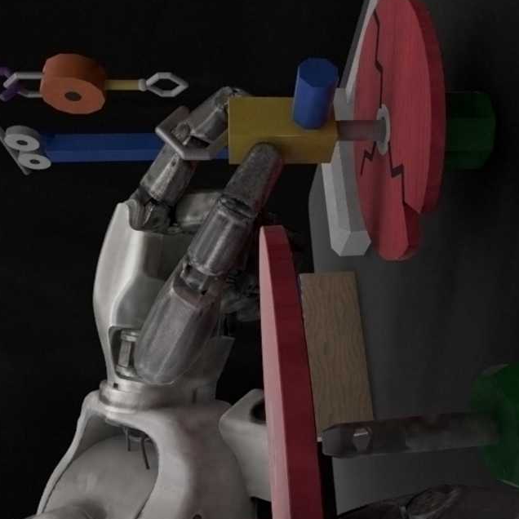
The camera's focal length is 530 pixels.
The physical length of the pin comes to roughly 31mm.
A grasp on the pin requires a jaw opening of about 16mm.
